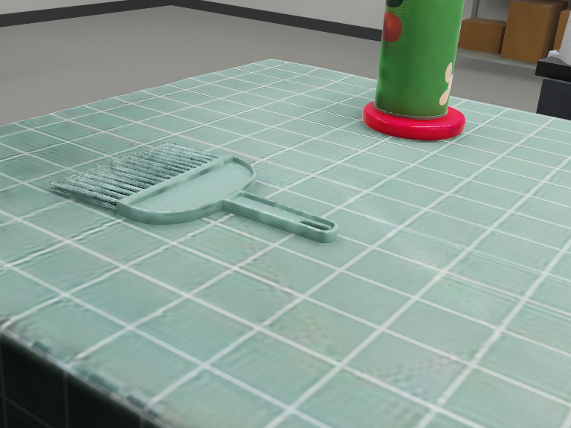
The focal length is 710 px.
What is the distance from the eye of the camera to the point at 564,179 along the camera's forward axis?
571 mm

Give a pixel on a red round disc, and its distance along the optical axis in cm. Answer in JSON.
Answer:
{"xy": [423, 127], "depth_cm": 63.4}

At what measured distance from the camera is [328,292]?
0.388 metres

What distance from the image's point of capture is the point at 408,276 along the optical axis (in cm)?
40.9

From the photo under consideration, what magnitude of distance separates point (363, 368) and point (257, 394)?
5.3 centimetres

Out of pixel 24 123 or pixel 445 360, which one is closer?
pixel 445 360

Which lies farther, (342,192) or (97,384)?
(342,192)

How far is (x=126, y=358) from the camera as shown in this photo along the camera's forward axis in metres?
0.324

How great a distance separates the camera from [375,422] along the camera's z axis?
11.59 inches

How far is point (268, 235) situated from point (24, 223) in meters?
0.152

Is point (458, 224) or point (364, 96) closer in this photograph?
point (458, 224)

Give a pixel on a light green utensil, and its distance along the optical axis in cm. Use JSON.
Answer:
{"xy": [197, 177], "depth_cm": 51.4}

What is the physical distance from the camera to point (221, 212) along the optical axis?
0.476 metres

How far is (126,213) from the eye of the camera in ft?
1.502

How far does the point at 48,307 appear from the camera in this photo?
0.359 meters

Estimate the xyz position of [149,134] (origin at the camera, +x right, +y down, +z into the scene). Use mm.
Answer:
(-117, -68, 613)

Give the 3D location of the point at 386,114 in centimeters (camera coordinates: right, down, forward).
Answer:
(9.3, -9.2, 65.5)

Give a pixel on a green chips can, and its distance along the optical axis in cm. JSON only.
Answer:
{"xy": [428, 61], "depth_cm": 62.5}

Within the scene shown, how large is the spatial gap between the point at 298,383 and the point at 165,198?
7.99 inches

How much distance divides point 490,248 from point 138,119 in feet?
1.147
